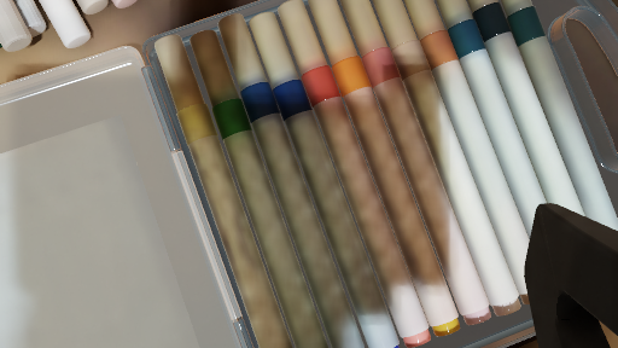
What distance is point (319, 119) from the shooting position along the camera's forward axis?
0.807 feet

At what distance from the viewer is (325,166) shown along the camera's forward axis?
24.1 centimetres

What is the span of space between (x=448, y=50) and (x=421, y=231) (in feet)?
0.213

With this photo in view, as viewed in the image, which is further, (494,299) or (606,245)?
(494,299)

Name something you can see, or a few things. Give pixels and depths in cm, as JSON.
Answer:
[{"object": "white marker", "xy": [375, 247], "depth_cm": 23.9}]

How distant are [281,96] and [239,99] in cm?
1.5

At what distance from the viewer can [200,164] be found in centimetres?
23.8

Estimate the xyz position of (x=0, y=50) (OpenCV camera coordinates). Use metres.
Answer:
(-0.108, -0.043, 0.248)

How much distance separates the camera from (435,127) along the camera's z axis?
0.808ft

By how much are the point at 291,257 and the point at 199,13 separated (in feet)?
0.311

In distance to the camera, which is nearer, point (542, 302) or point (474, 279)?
point (542, 302)

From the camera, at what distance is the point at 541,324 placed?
0.107m

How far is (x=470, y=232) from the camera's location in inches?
9.59

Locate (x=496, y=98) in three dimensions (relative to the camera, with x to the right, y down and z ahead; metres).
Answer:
(0.066, -0.027, 0.250)

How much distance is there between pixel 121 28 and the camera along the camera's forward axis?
25.3 cm

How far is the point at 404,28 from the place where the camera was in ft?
0.821

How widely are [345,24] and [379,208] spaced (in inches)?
2.62

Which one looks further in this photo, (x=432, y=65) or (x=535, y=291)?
(x=432, y=65)
